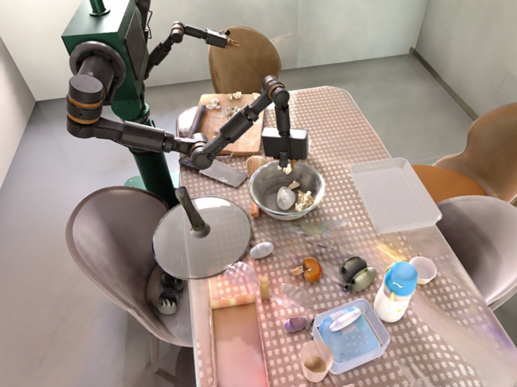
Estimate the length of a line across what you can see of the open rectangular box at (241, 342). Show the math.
Actual span ≈ 13.4 cm
Edges: (211, 347), (262, 340)
Span in the image = √((262 - 211)² + (347 - 340)²) = 51 px
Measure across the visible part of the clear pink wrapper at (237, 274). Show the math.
Actual span ≈ 7.4 cm
Edges: (230, 282), (248, 265)
Span in the image = √((248 - 230)² + (282 - 265)²) = 25 px
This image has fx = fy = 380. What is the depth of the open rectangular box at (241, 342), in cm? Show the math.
Depth = focal length × actual span / span in the image = 380 × 13.4 / 51 = 99.8 cm
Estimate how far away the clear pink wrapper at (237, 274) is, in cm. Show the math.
Depth = focal length × actual span / span in the image = 380 × 7.4 / 25 = 112.5 cm
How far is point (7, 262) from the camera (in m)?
2.102
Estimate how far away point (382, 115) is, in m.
2.840
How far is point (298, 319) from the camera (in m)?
1.024
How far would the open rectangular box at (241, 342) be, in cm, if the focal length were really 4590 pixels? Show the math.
Depth = focal length × actual span / span in the image = 4590 × 13.4 / 51 = 1206.0 cm
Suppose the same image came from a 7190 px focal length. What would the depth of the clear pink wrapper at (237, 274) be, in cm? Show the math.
Depth = focal length × actual span / span in the image = 7190 × 7.4 / 25 = 2128.2 cm
